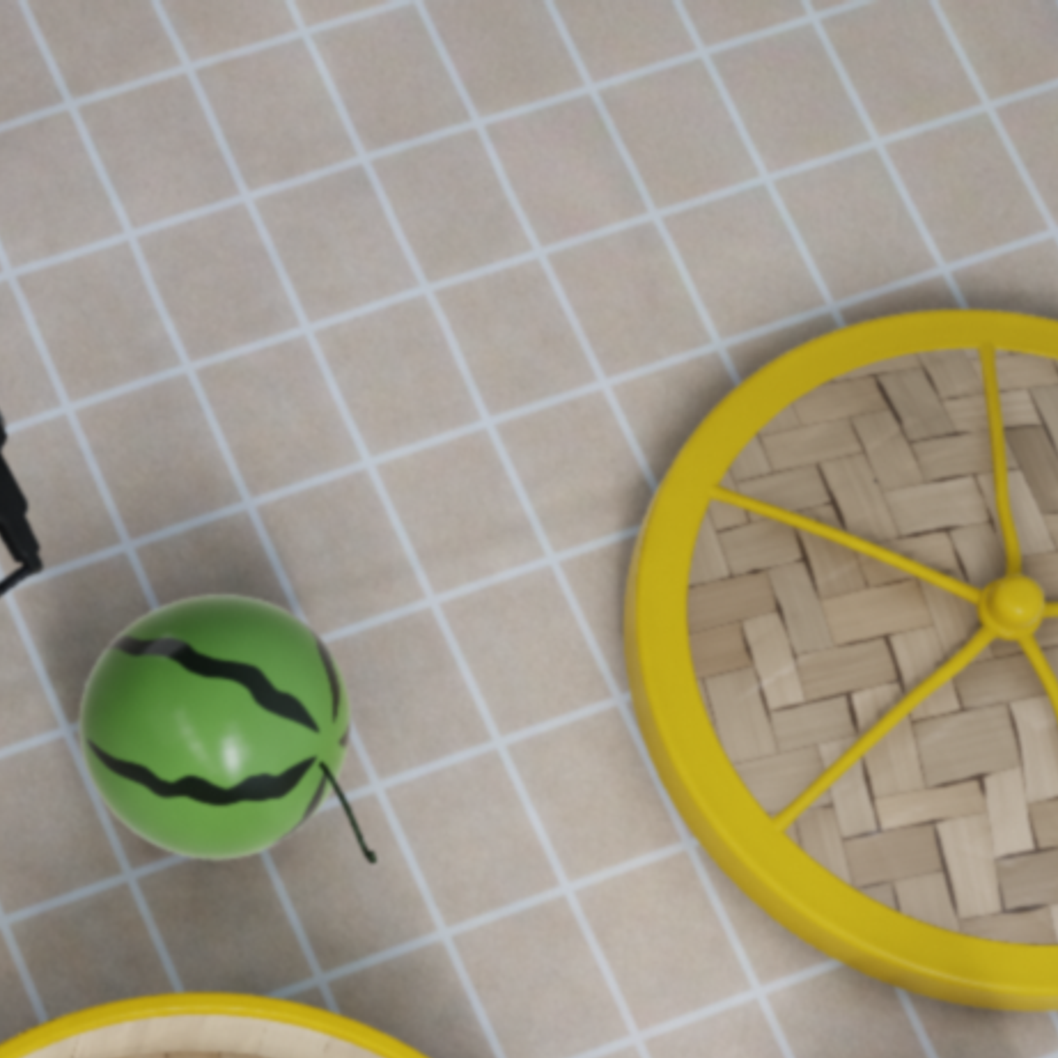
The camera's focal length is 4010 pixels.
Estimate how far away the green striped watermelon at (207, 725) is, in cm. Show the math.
Actual span ≈ 7.4 cm
Opposite edges: (80, 722), (351, 729)
Apparent span = √((351 − 80)² + (729 − 722)²) = 271 px
Distance = focal length × actual span ÷ apparent span = 4010 × 7.4 ÷ 271 = 109.5 cm
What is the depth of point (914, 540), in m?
1.161
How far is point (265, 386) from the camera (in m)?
1.197
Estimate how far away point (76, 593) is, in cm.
116.8
